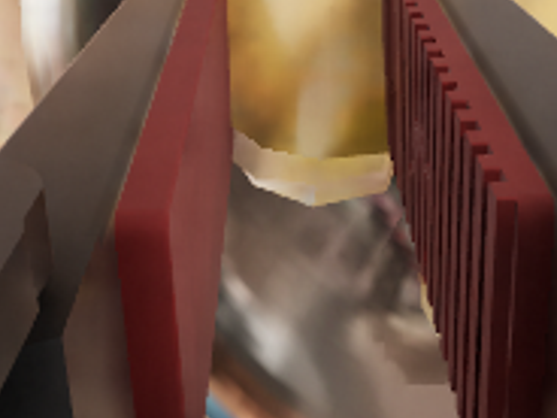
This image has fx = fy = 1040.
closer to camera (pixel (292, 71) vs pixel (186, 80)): Pixel (186, 80).
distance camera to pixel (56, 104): 7 centimeters.
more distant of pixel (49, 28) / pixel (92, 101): Pixel (49, 28).
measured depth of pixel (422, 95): 9 centimeters.
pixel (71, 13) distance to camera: 14 centimeters.
